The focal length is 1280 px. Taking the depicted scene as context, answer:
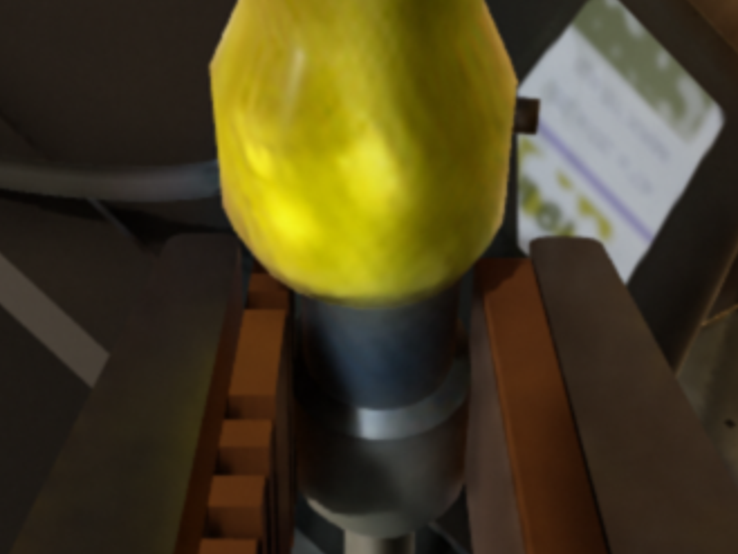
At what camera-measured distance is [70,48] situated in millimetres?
224

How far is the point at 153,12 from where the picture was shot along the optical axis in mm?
236

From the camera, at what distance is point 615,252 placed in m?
0.273

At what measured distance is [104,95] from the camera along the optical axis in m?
0.224

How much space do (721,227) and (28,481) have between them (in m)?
0.224

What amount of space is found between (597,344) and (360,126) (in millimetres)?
16

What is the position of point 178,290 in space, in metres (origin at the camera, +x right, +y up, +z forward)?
(-0.010, -0.001, 0.065)

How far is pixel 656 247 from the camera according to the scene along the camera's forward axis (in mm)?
281

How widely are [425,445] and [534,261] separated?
1.2 centimetres

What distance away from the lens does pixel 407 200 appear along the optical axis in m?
0.056

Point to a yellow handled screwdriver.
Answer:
(324, 28)

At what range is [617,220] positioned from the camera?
0.278 metres

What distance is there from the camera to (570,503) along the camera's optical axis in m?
0.049

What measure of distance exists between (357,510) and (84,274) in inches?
5.29

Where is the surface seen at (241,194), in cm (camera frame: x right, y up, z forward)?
(-0.6, 0.4, 6.0)
